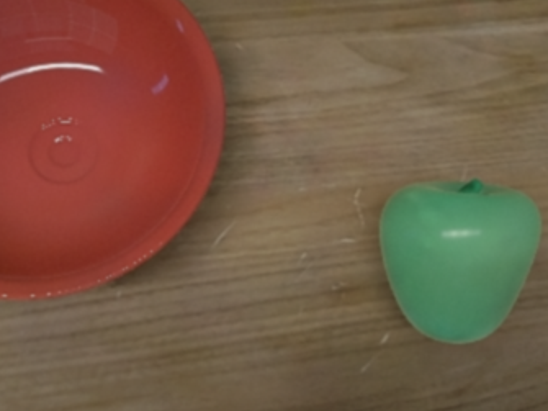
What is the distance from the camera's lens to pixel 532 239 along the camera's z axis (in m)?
0.24

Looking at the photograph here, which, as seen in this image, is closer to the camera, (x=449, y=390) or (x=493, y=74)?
(x=449, y=390)

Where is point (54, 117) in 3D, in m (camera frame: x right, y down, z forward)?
(-0.111, -0.044, 0.303)

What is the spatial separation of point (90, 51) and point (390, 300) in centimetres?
19.8

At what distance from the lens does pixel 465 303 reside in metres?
0.24

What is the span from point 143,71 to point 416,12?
159 mm

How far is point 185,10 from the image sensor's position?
0.27 meters

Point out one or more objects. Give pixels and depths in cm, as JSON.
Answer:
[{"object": "red bowl", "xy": [41, 58], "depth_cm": 30.5}, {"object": "green apple", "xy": [465, 251], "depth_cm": 23.7}]

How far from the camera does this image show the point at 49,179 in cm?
29.5

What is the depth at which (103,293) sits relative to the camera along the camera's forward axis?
0.940 feet

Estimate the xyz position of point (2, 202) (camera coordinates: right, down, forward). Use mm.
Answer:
(-132, -1, 287)

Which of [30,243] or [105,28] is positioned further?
[105,28]

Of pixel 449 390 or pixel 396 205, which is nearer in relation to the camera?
pixel 396 205

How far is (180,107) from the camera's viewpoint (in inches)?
11.47

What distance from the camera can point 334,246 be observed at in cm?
30.3

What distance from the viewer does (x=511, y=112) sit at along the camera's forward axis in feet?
1.09

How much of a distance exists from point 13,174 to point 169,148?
78 mm

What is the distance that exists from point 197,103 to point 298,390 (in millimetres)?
145
